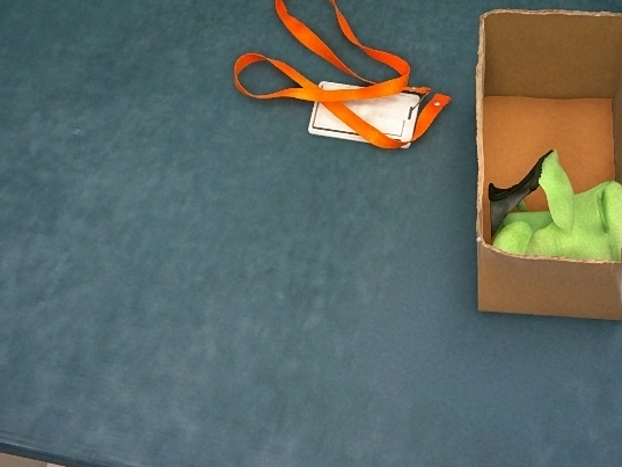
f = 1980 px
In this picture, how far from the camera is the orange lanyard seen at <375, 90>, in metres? 1.87
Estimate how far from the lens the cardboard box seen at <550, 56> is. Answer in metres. 1.80
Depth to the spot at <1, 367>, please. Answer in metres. 1.80
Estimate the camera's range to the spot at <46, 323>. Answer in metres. 1.82
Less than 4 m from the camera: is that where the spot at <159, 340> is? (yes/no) Yes.
